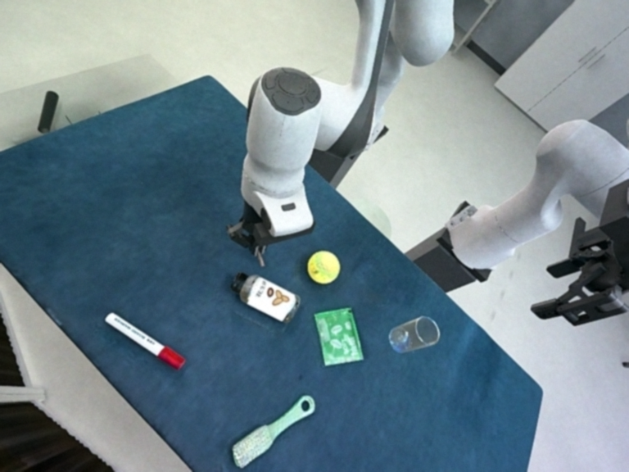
From the viewpoint of this photo, the spot at (x=44, y=417) is 34 inches away.
Given the green packet at (x=332, y=322) and the light green brush at (x=261, y=440), the farther one from the lens is the green packet.
The spot at (x=215, y=119) lies at roughly 30 inches from the camera.
Relative to the camera, the white marker at (x=124, y=325) sits at a depth of 19 inches.
The Euclidean distance from the bottle at (x=283, y=304) to the clear glass cup at (x=421, y=336) measures 12 inches.
The spot at (x=280, y=220) appears at a camera distance of 16 inches.
